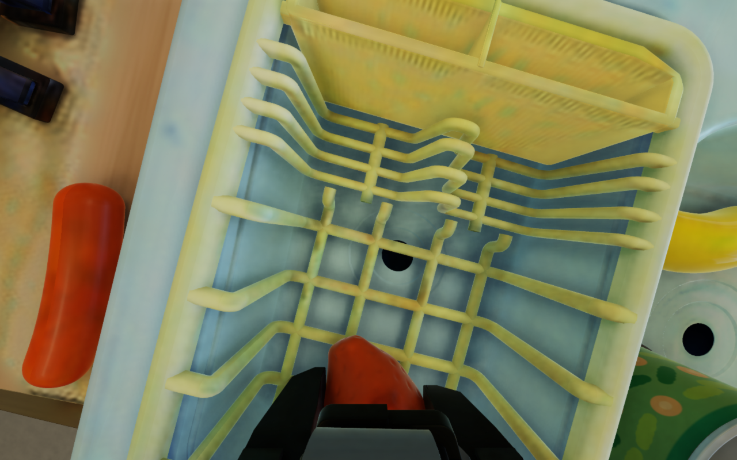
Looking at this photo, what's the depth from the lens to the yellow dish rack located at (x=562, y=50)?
7.8 centimeters
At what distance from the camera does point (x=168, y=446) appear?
7.7 centimeters
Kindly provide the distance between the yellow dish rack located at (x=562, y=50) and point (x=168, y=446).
16.1 centimeters
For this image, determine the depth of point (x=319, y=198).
13.2 centimeters
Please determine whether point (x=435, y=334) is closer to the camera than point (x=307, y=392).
no
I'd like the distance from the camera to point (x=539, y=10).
7.4 centimeters
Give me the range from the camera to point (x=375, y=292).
12.5 centimeters
